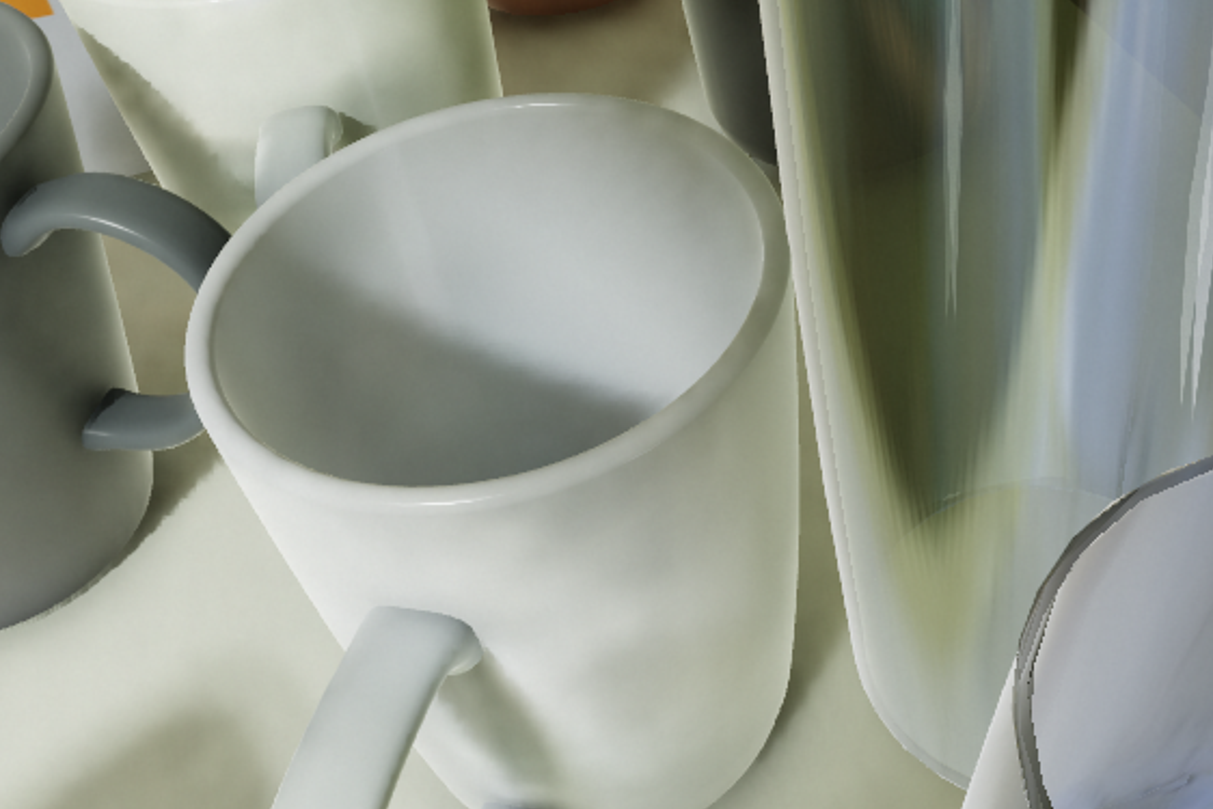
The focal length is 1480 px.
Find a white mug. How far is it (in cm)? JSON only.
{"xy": [525, 451], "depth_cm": 26.5}
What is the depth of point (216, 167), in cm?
28.2
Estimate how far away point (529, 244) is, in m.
0.24
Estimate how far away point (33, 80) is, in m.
0.24
